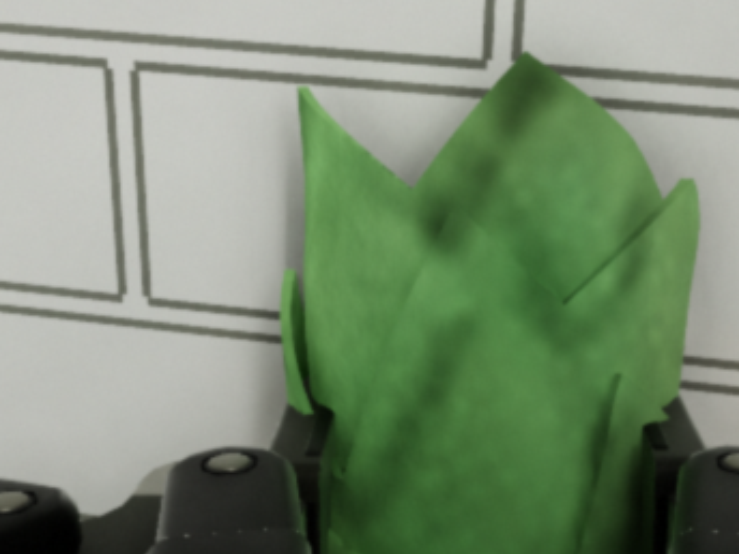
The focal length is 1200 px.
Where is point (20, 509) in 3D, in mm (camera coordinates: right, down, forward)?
(-29, 20, 105)

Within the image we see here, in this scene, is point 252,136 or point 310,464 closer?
point 310,464

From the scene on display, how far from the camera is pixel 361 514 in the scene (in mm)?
128

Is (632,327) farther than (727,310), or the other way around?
(727,310)

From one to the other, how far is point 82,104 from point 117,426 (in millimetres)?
48

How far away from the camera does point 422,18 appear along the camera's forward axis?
0.145m

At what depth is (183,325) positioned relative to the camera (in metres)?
0.170

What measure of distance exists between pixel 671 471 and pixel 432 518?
0.99 inches

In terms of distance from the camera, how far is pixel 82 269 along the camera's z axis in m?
0.171

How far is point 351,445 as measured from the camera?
0.431 ft

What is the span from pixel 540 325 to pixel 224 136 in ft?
0.180

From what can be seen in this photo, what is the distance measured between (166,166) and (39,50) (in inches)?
0.87

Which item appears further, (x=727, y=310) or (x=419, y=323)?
(x=727, y=310)

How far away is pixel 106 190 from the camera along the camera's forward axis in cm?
16.5

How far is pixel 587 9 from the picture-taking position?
0.140 meters

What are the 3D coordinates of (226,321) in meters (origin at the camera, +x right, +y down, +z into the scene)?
(-0.020, 0.006, 0.168)

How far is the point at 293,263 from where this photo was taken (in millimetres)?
162

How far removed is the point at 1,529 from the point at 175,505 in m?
0.014

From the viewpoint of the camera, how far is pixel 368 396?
12.7 cm

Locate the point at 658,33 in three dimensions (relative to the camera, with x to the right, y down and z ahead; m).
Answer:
(0.034, -0.029, 0.139)

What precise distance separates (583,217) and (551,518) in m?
0.032
